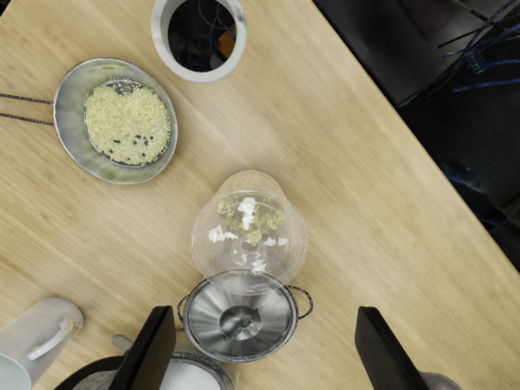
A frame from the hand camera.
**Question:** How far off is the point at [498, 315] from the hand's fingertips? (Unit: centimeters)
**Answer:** around 41.9 centimeters

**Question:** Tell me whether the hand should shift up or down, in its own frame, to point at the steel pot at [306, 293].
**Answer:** down

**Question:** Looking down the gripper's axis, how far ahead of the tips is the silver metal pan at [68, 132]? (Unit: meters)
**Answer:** around 0.150 meters

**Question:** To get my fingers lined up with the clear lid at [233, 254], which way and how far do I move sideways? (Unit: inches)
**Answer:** left 0.8 inches

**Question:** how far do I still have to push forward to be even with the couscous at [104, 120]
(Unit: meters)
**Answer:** around 0.164 meters

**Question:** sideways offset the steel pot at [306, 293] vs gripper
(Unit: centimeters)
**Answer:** right 5.0 centimeters

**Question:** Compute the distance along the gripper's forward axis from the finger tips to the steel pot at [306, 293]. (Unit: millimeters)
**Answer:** around 126 millimeters

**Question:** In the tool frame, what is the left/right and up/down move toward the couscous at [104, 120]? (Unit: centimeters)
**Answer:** left 16.7 centimeters / up 9.2 centimeters

